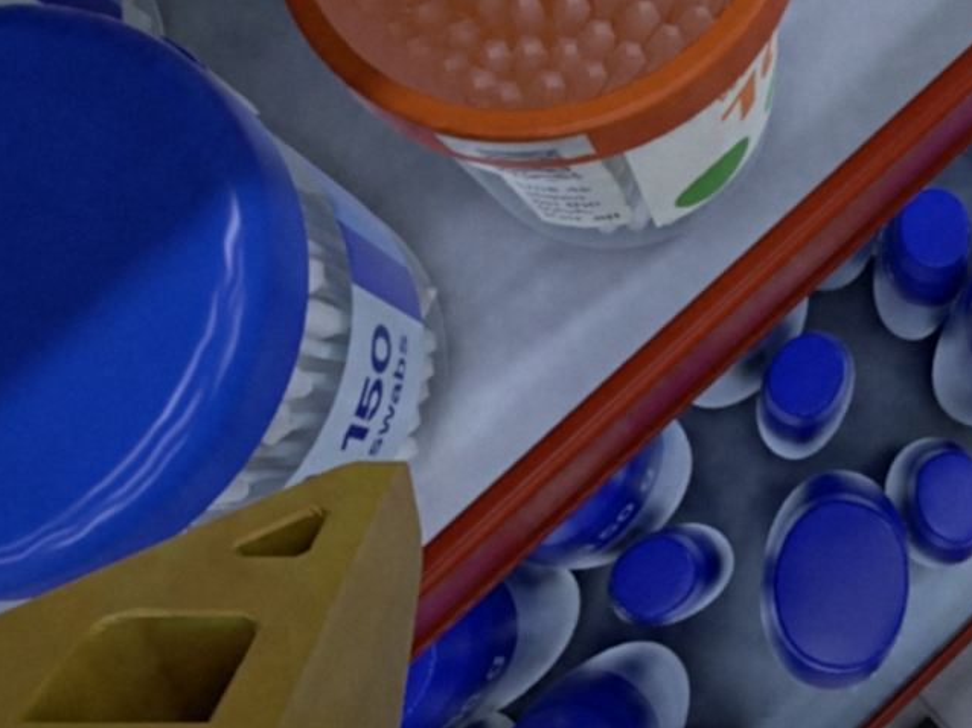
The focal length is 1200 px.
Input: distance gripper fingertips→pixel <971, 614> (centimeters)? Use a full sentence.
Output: The separation between the fingertips and pixel <971, 614> measures 43.6 cm.
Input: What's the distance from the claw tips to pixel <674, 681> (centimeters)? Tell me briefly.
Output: Straight-line range from the fingertips to pixel <674, 681>: 36.6 cm.
